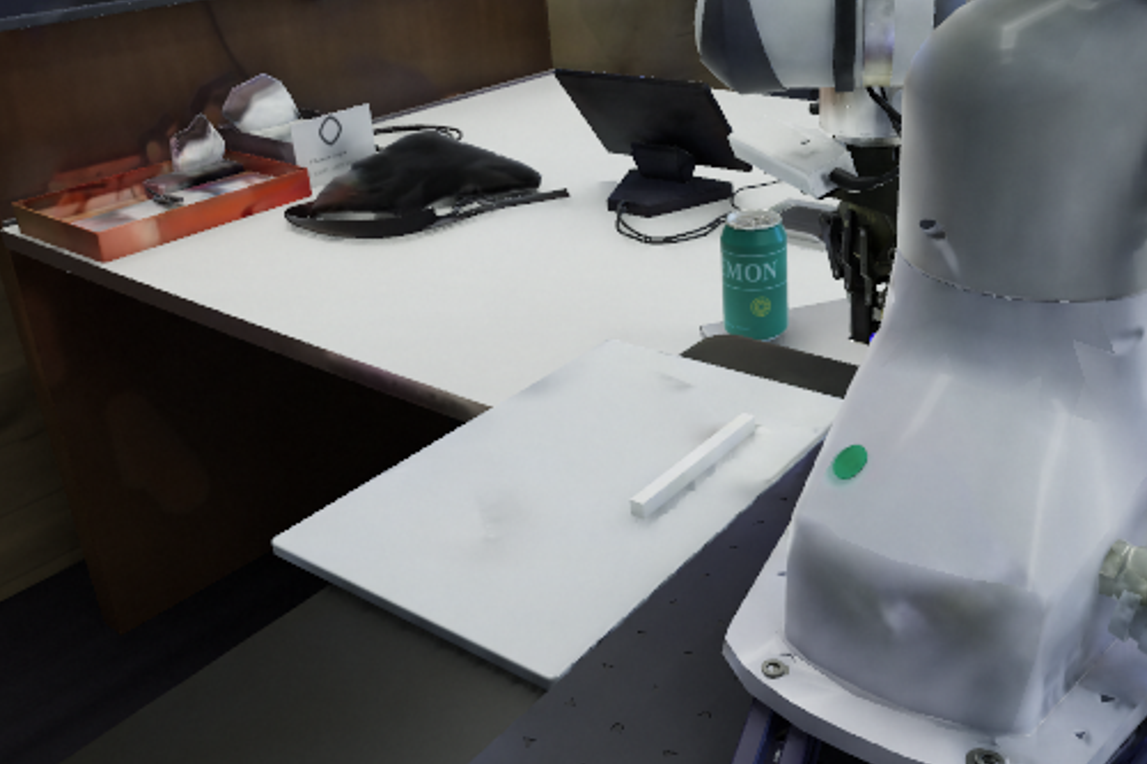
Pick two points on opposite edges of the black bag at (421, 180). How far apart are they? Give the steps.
Actual size ≈ 33.9 cm
Endpoints: (284, 213), (513, 159)
Apparent size = √((513 − 284)² + (213 − 159)²) = 235 px
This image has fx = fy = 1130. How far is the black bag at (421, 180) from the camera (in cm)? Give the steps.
Depth = focal length × actual size ÷ apparent size = 1130 × 33.9 ÷ 235 = 163.0 cm
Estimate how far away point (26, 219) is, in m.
1.587
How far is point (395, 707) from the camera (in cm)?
49.3
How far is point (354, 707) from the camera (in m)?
0.495
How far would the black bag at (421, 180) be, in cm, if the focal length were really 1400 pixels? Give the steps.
Depth = focal length × actual size ÷ apparent size = 1400 × 33.9 ÷ 235 = 202.0 cm
